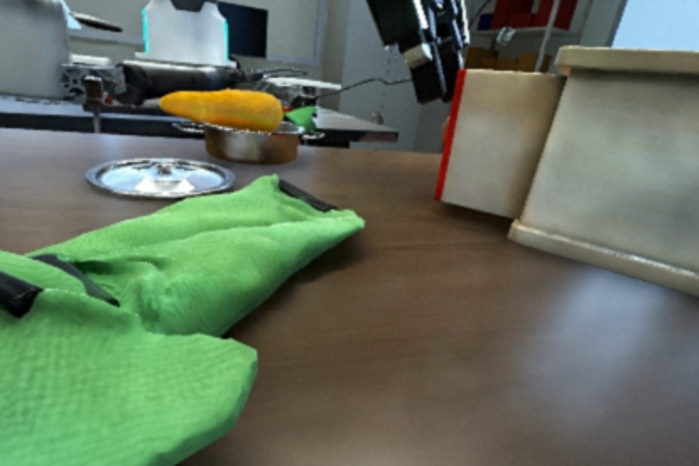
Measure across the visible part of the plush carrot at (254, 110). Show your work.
Real size ~ 14.6 cm
Opposite edges: (159, 102), (310, 116)
Size in pixels = sqrt((310 - 159)**2 + (116 - 102)**2) = 152 px
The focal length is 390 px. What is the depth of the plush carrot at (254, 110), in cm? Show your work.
Distance = focal length * real size / size in pixels = 390 * 14.6 / 152 = 37.5 cm
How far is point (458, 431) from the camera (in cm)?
10.8
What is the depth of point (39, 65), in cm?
53.7
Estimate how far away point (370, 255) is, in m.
0.206
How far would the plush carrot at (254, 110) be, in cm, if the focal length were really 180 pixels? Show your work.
Distance = focal length * real size / size in pixels = 180 * 14.6 / 152 = 17.3 cm
